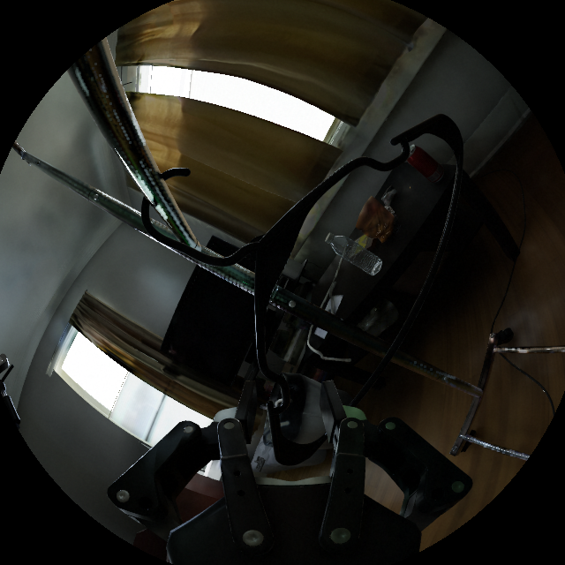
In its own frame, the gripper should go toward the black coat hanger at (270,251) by 1.1 cm left and 9.1 cm up.
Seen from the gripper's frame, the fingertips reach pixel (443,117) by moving 15.3 cm right, 23.3 cm up and 2.4 cm forward.
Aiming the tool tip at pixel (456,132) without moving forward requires 17.2 cm right and 22.3 cm up.
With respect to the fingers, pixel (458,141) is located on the right.
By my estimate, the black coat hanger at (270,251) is 13.0 cm from the camera.
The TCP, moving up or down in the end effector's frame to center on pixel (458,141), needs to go 21.1 cm up.
